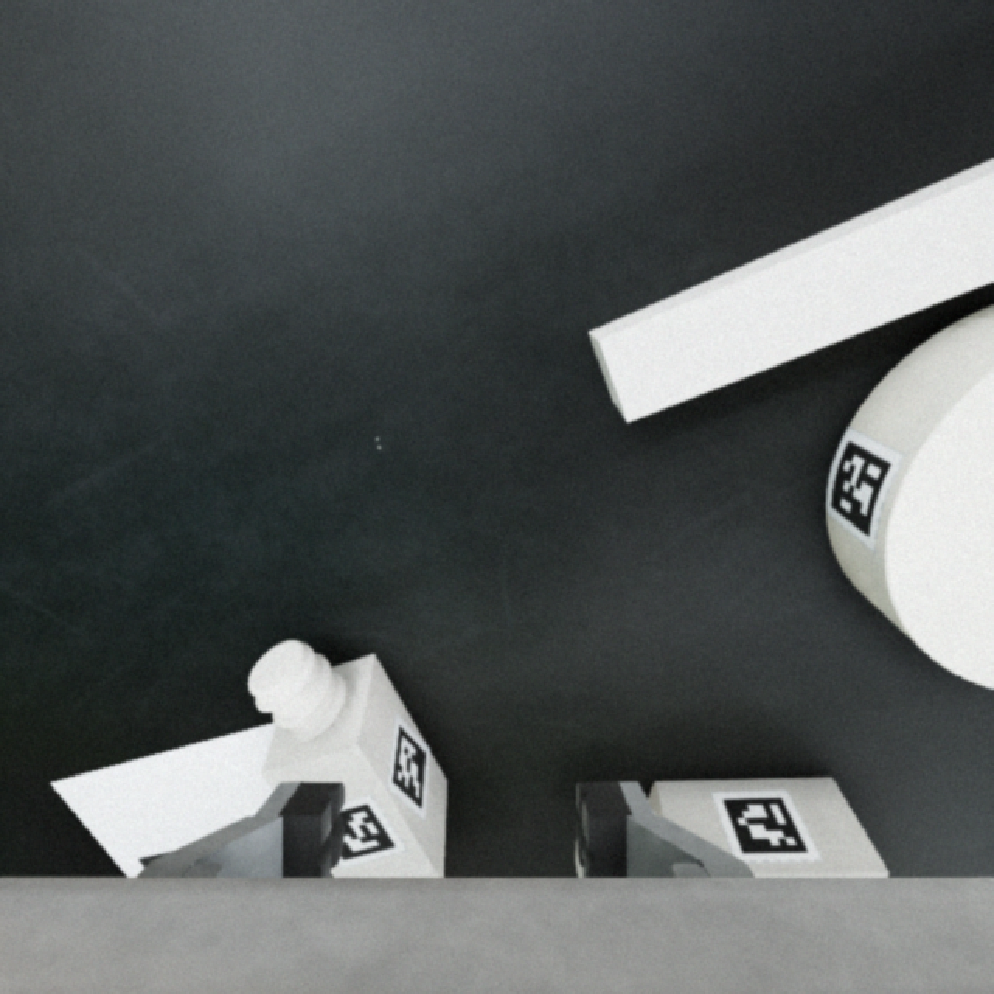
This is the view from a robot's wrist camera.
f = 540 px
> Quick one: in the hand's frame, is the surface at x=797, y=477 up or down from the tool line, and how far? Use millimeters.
Up by 82 millimeters.
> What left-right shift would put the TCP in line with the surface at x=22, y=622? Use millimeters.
Left by 163 millimeters.
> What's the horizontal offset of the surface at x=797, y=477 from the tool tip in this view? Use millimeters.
Right by 95 millimeters.
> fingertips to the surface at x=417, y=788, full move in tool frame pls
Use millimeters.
Left by 18 millimeters; down by 21 millimeters; forward by 50 millimeters.
